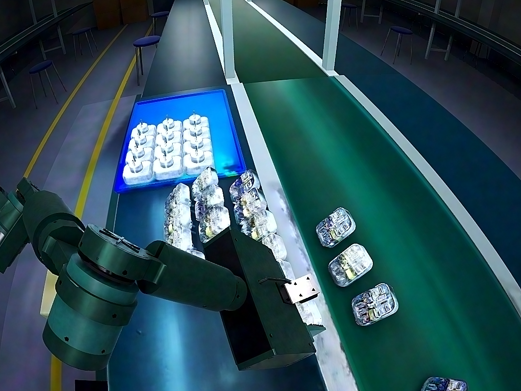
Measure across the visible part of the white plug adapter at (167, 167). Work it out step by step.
Physical span ≈ 7.1 cm
Endpoints: (165, 151), (169, 178)
Span in the image = √((169 - 165)² + (178 - 151)²) = 27 px
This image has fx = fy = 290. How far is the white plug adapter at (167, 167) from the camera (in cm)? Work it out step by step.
Depth = focal length × physical span / span in the image = 290 × 7.1 / 27 = 76.3 cm
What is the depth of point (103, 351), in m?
0.15
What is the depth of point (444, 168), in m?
0.80
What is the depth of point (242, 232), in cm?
61.7
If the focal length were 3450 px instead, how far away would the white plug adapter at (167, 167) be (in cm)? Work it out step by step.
Depth = focal length × physical span / span in the image = 3450 × 7.1 / 27 = 907.2 cm
